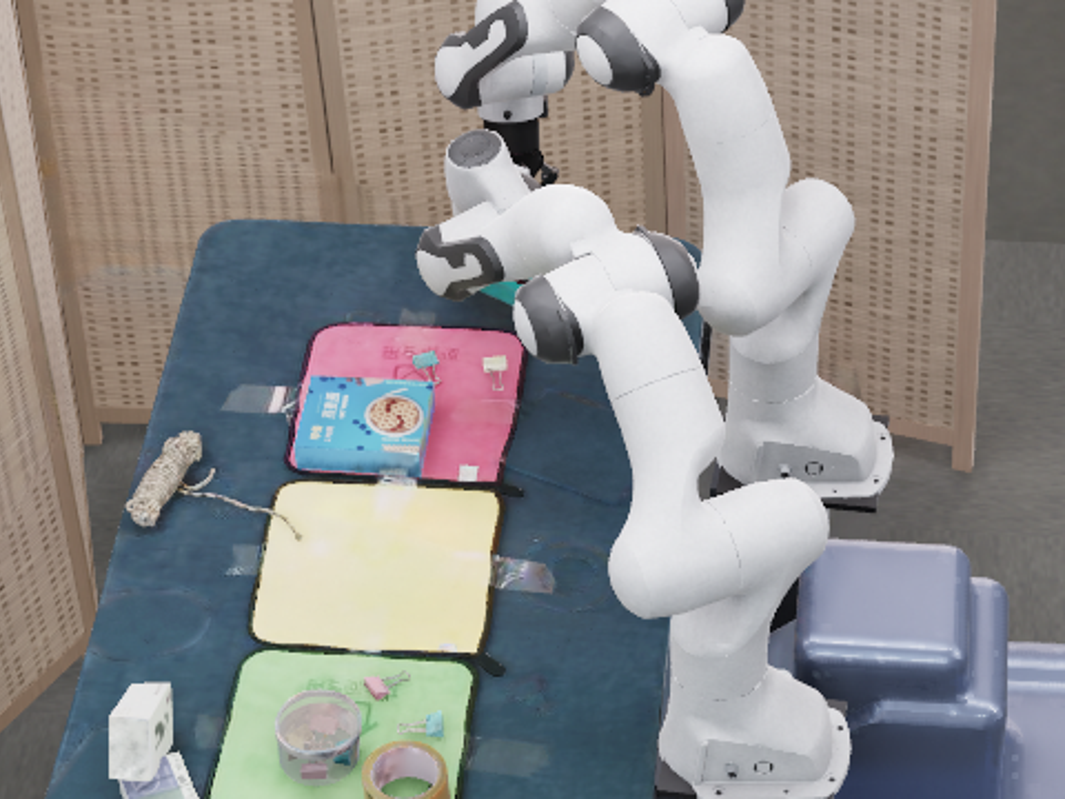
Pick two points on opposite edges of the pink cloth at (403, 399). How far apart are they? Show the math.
True size: about 30.4 cm
Edge pixels: (295, 393), (521, 406)
Size in the image = sqrt((521 - 295)^2 + (406 - 393)^2) = 226 px
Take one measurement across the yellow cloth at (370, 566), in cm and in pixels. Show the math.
True size: about 37.5 cm
Edge pixels: (262, 552), (551, 590)
Size in the image = sqrt((551 - 262)^2 + (590 - 552)^2) = 291 px
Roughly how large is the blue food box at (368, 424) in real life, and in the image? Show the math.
True size: about 17.1 cm
Edge pixels: (300, 420), (430, 429)
Size in the image = sqrt((430 - 300)^2 + (429 - 420)^2) = 130 px
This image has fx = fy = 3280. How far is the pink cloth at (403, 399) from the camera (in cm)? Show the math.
Depth = focal length * true size / size in the image = 3280 * 30.4 / 226 = 441.2 cm
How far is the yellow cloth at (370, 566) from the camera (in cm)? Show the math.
Depth = focal length * true size / size in the image = 3280 * 37.5 / 291 = 422.7 cm
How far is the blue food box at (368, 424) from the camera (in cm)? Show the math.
Depth = focal length * true size / size in the image = 3280 * 17.1 / 130 = 431.4 cm
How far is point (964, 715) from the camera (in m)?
3.962
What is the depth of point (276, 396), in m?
4.393
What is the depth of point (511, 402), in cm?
434.2
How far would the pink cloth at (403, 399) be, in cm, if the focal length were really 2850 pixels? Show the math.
Depth = focal length * true size / size in the image = 2850 * 30.4 / 226 = 383.4 cm
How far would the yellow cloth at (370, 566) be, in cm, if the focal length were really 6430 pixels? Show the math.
Depth = focal length * true size / size in the image = 6430 * 37.5 / 291 = 828.6 cm
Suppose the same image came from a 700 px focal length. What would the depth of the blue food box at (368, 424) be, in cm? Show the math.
Depth = focal length * true size / size in the image = 700 * 17.1 / 130 = 92.1 cm
